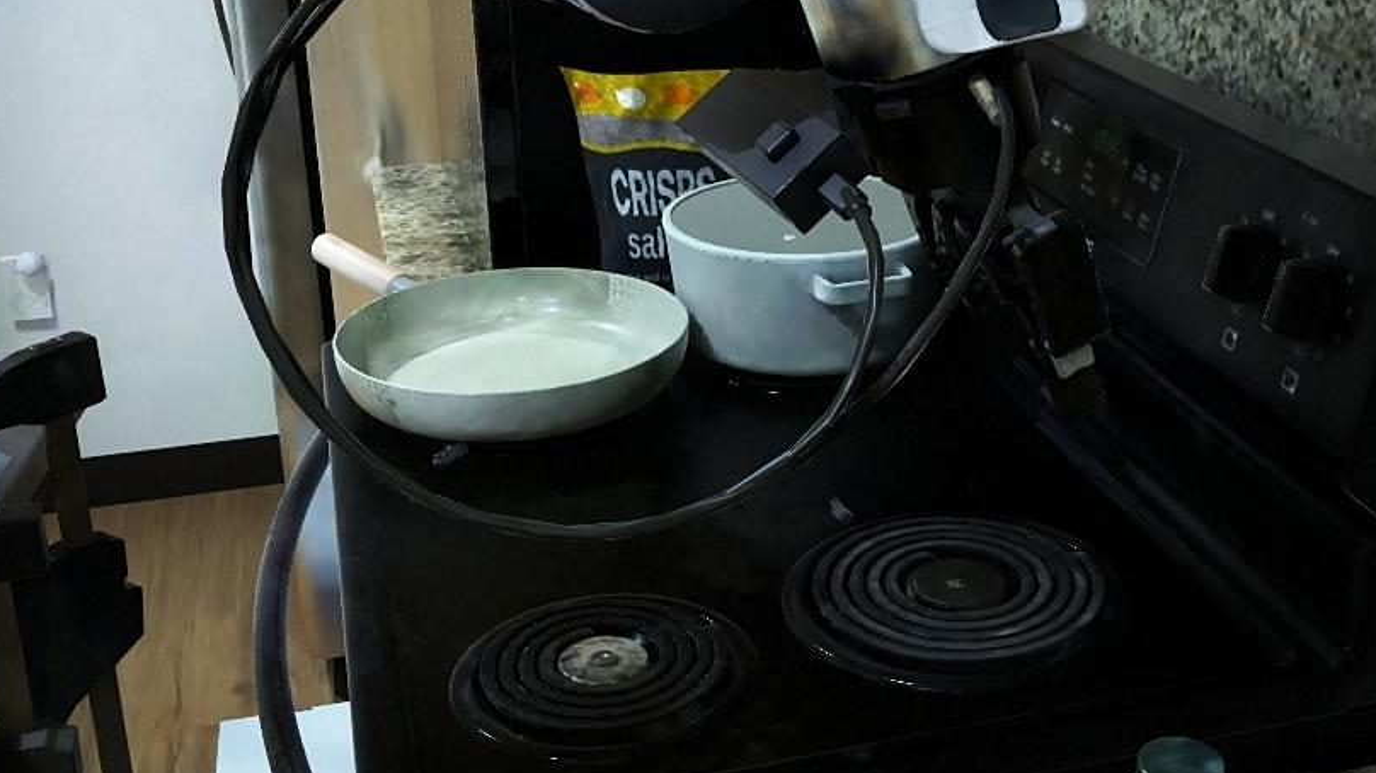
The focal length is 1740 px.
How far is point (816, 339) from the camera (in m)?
1.432
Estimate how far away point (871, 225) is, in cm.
61.9
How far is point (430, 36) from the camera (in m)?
2.312
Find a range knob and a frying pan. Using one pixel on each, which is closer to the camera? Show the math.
Range knob: pixel (1313, 292), depth: about 102.2 cm
Frying pan: pixel (511, 322), depth: about 155.9 cm
Compare the depths: 102.2 < 155.9
Closer to the camera: range knob
